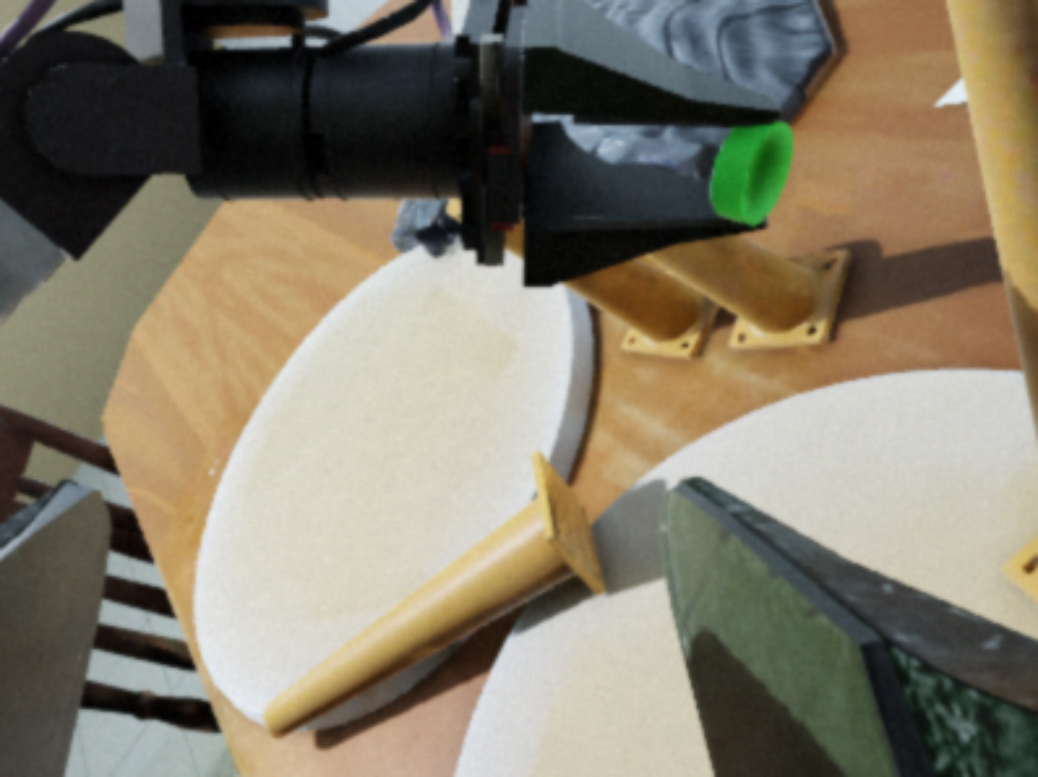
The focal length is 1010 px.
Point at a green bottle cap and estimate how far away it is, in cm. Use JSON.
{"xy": [739, 199], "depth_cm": 31.6}
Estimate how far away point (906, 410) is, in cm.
47.4
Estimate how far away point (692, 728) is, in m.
0.47
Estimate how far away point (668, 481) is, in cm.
55.8
